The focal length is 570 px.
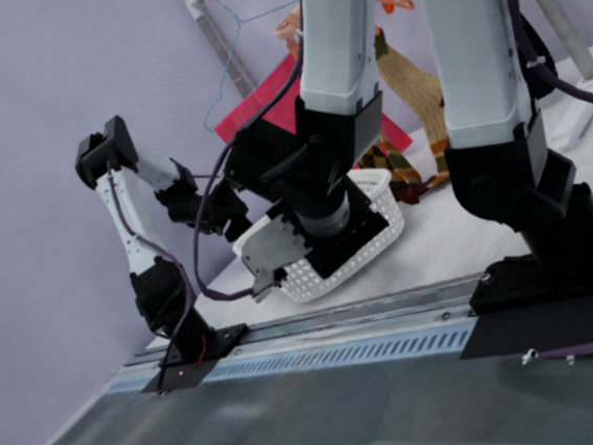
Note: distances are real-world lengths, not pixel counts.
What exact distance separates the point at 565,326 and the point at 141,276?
64.2 cm

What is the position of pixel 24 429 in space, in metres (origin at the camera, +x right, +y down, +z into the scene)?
(-0.493, 0.375, 1.014)

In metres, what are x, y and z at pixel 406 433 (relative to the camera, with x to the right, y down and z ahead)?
(0.086, 0.164, 0.453)

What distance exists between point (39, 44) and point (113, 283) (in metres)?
0.550

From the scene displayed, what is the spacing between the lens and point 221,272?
134.1cm

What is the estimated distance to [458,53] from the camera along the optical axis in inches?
16.78

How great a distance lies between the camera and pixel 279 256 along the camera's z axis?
65.2 centimetres

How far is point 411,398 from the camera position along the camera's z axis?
0.486 meters

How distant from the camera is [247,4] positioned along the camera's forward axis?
4.883 ft

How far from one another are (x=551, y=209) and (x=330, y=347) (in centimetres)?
30.7

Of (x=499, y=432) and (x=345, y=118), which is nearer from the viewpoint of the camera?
(x=499, y=432)

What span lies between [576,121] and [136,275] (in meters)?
0.675

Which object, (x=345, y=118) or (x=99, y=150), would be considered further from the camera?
(x=99, y=150)

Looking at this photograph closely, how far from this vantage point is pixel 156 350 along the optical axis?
3.630 feet

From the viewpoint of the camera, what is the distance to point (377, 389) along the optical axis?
528 millimetres

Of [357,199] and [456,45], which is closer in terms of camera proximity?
[456,45]

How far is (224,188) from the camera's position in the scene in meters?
1.146
